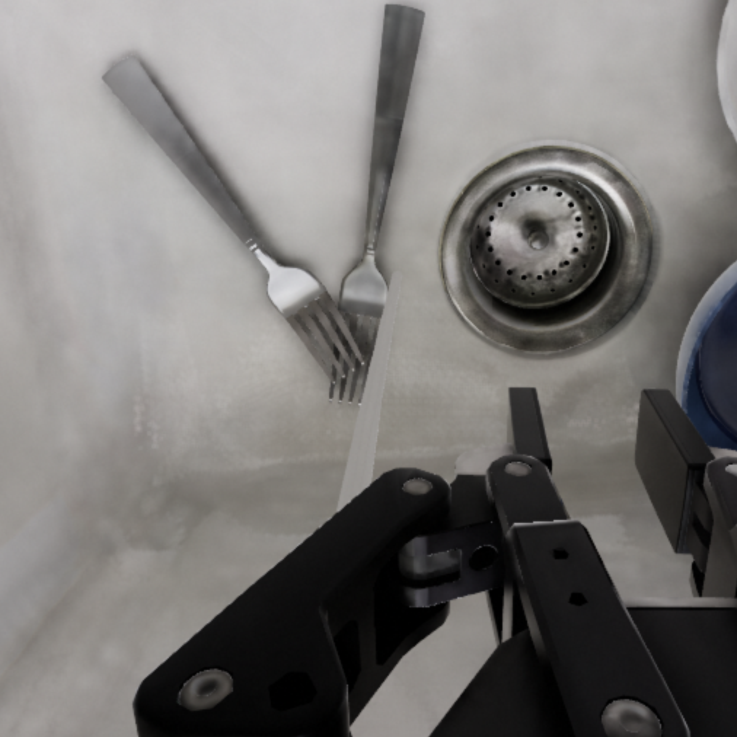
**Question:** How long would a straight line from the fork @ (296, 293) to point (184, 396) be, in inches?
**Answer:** 3.6 inches

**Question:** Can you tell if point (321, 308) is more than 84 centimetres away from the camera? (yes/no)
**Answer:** No

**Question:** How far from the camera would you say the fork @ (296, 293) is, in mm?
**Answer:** 370 millimetres

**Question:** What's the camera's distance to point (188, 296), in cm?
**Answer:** 38.2 centimetres

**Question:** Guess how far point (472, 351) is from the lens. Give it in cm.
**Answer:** 37.4 centimetres

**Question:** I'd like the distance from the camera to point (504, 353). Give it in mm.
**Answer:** 373 millimetres

